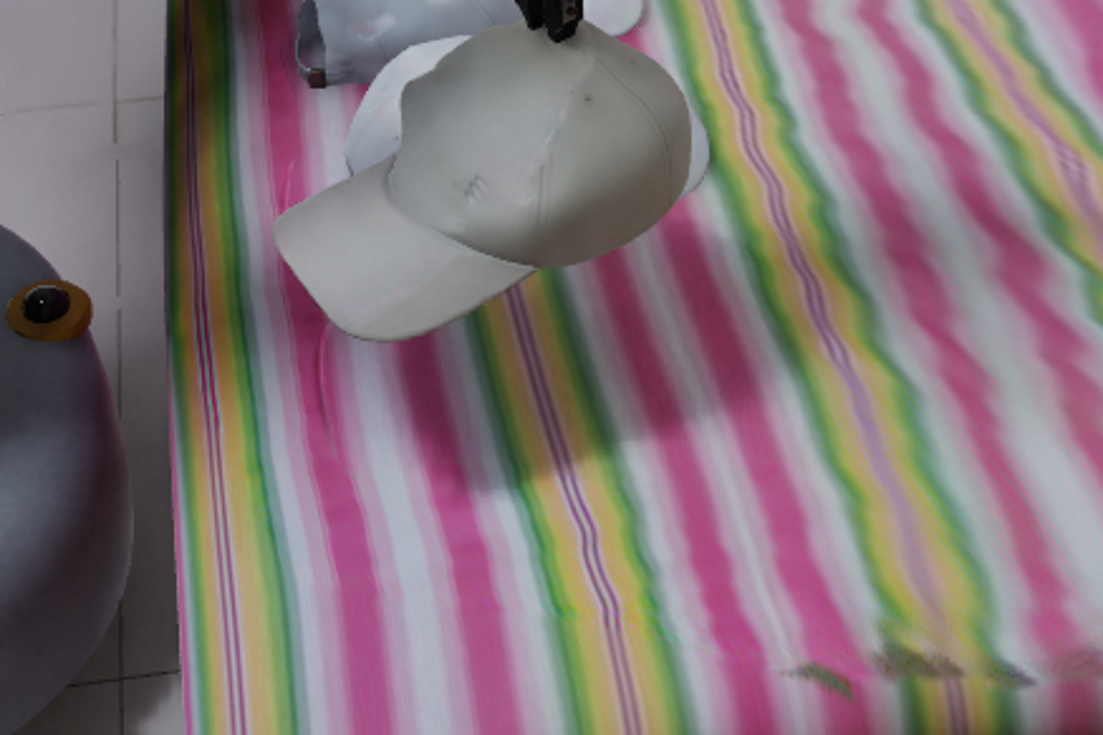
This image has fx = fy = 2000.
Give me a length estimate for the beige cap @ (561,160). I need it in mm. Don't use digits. two hundred fifty-eight millimetres
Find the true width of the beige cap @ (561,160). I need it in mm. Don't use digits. one hundred forty-five millimetres
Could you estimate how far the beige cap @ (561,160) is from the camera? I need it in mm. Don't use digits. one thousand one hundred seventy-two millimetres
